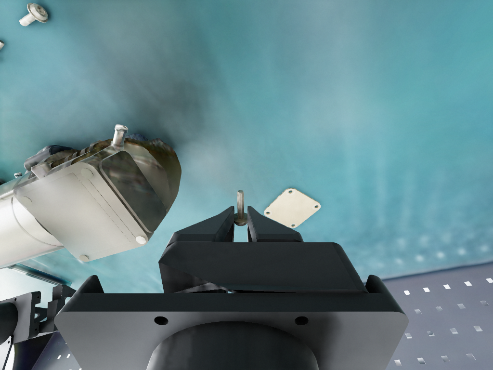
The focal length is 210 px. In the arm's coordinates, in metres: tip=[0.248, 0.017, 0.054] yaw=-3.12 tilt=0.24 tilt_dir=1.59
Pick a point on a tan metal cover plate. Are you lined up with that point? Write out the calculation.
Tan metal cover plate: pixel (288, 204)
Going straight down, the gripper lands at: (243, 138)
Gap right in the image ≈ 0.070 m
Gap up in the image ≈ -0.111 m
Image right, in the arm's axes = (cos(yaw), sin(yaw)) = (cos(-3.12), sin(-3.12)) = (-1.000, -0.022)
Image up, in the arm's axes = (-sin(yaw), cos(yaw)) = (0.022, -1.000)
Move = gap right * image right + gap up * image up = 0.070 * (-1.000, -0.022) + (-0.111) * (0.022, -1.000) = (-0.072, 0.109) m
Target = tip + move = (0.248, 0.017) + (-0.072, 0.109) = (0.176, 0.126) m
Length of the move = sqrt((-0.072)^2 + 0.109^2) = 0.131 m
Lined up (within 0.02 m)? 0.131 >= 0.02, so no
